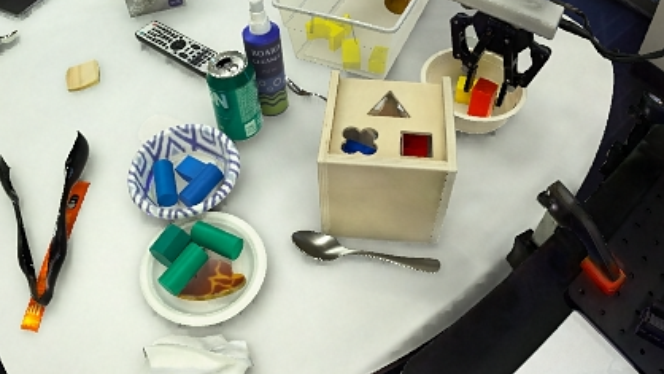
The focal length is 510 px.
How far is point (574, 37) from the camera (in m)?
0.819
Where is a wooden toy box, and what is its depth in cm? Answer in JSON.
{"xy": [382, 180], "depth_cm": 51.2}
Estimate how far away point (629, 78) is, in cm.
178.1
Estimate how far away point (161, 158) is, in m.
0.698
